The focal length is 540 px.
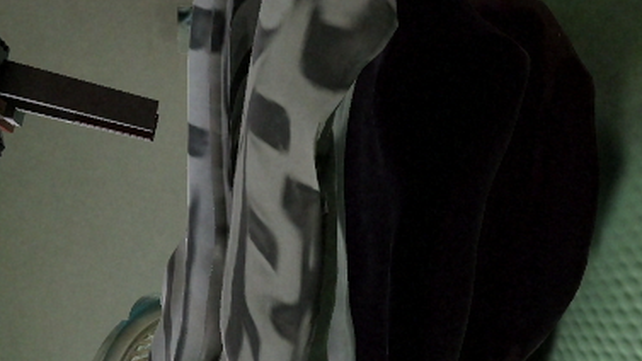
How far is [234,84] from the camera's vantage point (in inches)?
6.79

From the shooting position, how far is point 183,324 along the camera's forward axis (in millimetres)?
184

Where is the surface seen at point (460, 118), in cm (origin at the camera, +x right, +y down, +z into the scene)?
(4.2, -1.9, 16.8)

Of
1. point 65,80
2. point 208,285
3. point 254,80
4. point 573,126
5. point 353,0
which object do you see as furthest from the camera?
point 65,80

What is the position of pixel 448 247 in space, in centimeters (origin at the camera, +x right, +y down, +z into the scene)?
(4.3, 2.3, 18.3)

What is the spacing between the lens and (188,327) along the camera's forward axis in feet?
0.599

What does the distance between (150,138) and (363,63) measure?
0.305 meters

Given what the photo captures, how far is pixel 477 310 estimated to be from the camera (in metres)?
0.225

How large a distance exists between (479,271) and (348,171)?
9.6cm

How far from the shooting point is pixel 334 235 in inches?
5.14

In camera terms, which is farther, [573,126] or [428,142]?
[573,126]

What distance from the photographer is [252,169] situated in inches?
5.57

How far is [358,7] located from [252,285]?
81mm

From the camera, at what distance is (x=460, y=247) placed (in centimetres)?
18.6

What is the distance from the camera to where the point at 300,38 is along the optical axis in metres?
0.119

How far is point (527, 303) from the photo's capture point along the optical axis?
0.214 m

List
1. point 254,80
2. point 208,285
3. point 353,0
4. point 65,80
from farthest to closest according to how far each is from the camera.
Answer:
point 65,80, point 208,285, point 254,80, point 353,0

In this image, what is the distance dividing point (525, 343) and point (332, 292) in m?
0.121

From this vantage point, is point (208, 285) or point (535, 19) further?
point (535, 19)

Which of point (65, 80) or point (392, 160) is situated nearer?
point (392, 160)

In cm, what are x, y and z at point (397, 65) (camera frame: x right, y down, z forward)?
(2.6, -3.9, 18.7)

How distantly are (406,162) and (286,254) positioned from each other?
6.5 cm

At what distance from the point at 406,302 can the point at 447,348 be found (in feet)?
0.084
